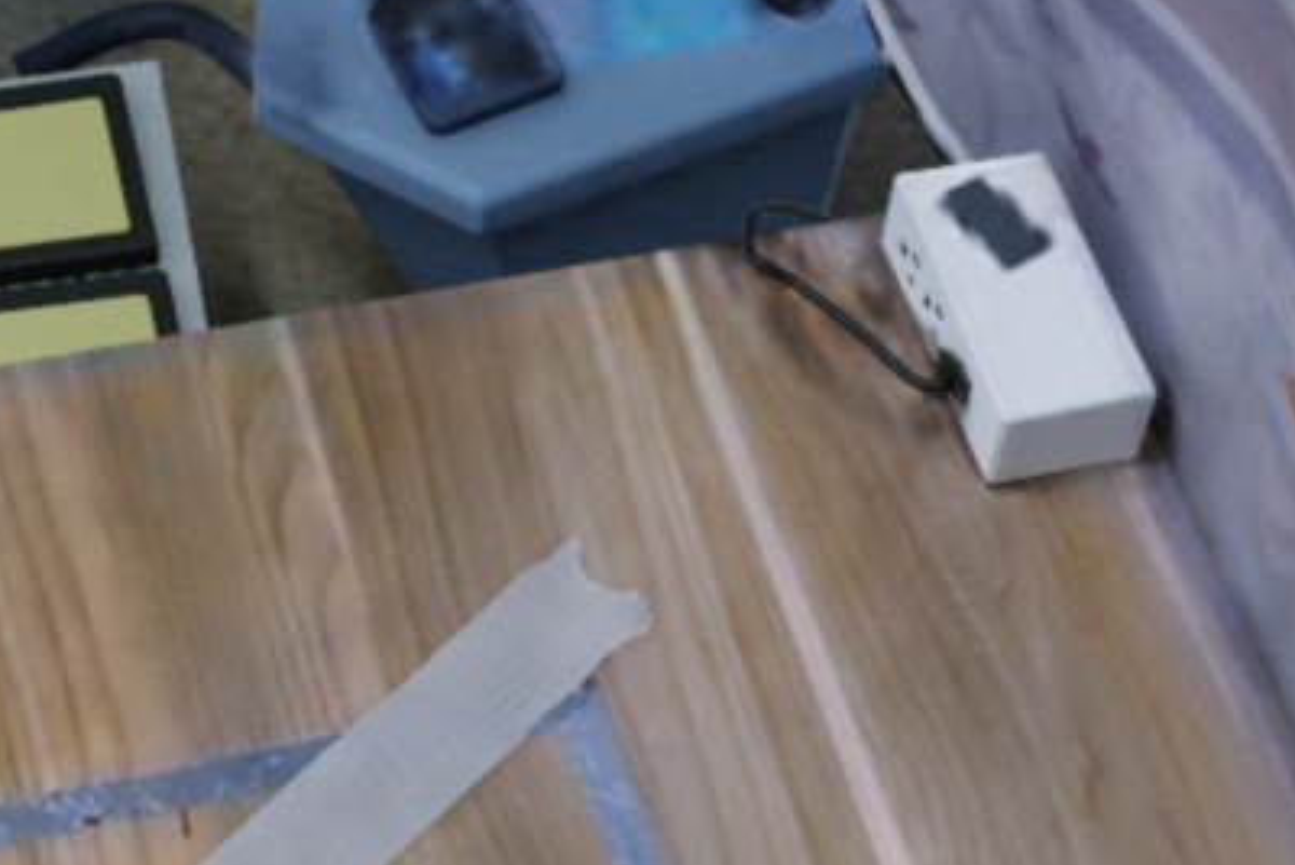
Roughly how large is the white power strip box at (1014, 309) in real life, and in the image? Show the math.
Actual size ≈ 14.7 cm
Edges: (951, 165), (1084, 469)
Size in pixels = √((1084 - 951)² + (469 - 165)²) = 332 px
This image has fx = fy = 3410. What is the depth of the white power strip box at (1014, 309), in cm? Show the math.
Distance = focal length × actual size / size in pixels = 3410 × 14.7 / 332 = 151.0 cm
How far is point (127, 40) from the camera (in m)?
2.270
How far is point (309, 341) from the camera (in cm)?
143.3
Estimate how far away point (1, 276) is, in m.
2.116
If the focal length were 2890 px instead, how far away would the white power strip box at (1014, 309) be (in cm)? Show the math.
Distance = focal length × actual size / size in pixels = 2890 × 14.7 / 332 = 128.0 cm
